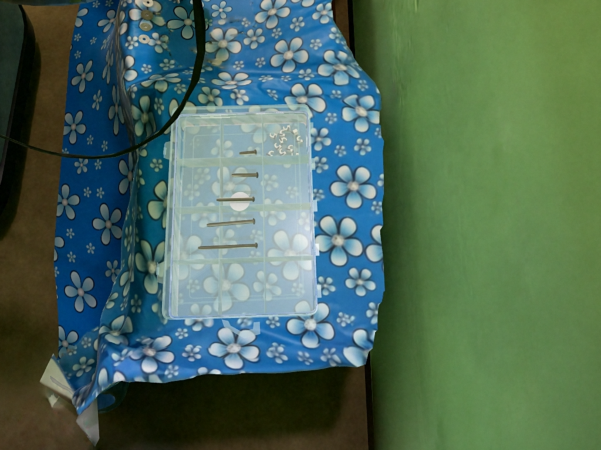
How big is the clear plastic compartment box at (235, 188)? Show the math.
True span ≈ 29.3 cm
Edge pixels: (234, 105), (239, 318)
Span in the image = √((239 − 234)² + (318 − 105)²) = 213 px
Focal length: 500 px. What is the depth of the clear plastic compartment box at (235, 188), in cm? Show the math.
Depth = focal length × true span ÷ span in the image = 500 × 29.3 ÷ 213 = 68.8 cm
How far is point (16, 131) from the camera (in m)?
0.918
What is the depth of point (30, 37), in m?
0.967
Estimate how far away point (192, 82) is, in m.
0.491
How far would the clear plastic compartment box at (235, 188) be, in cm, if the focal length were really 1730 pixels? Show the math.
Depth = focal length × true span ÷ span in the image = 1730 × 29.3 ÷ 213 = 238.0 cm
